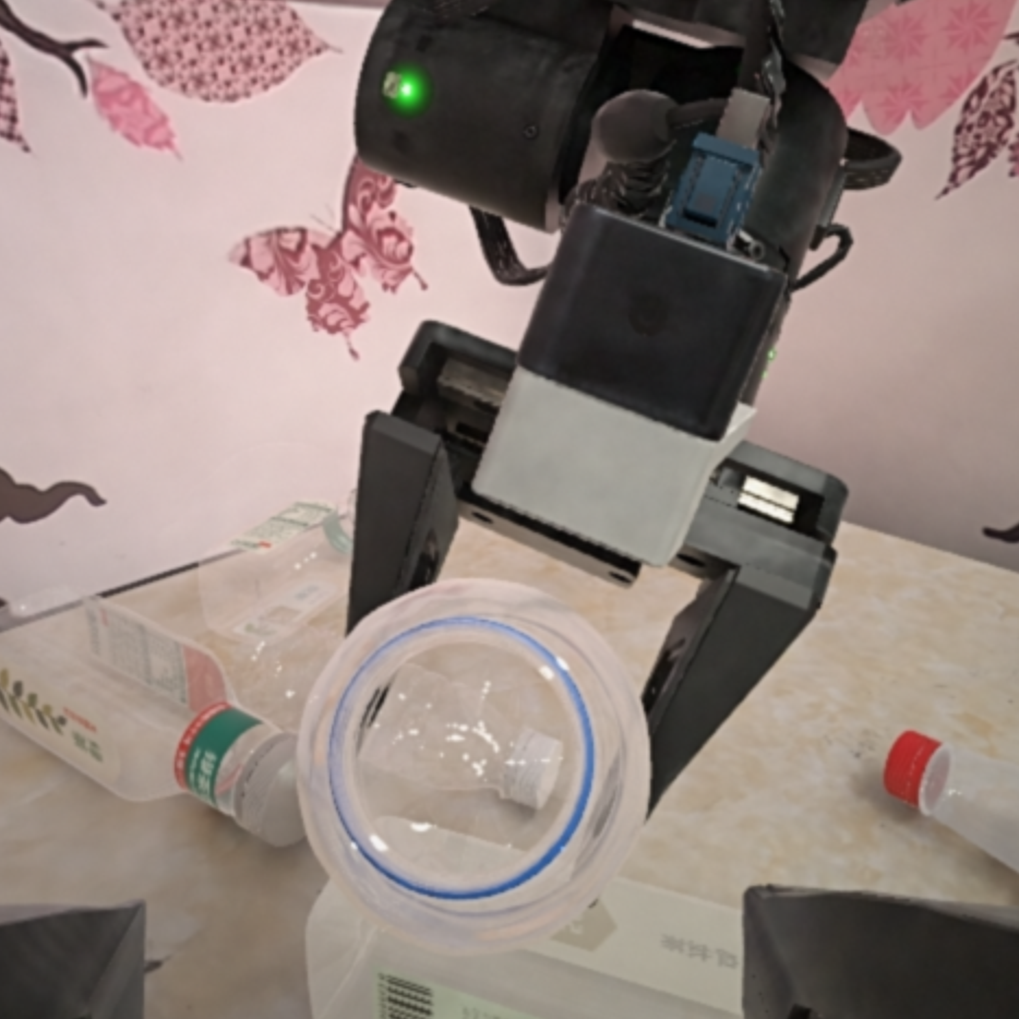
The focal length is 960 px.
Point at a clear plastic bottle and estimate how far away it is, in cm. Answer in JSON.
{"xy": [446, 790], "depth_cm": 23.8}
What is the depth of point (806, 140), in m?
0.243
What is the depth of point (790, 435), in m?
0.837
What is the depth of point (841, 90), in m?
0.743
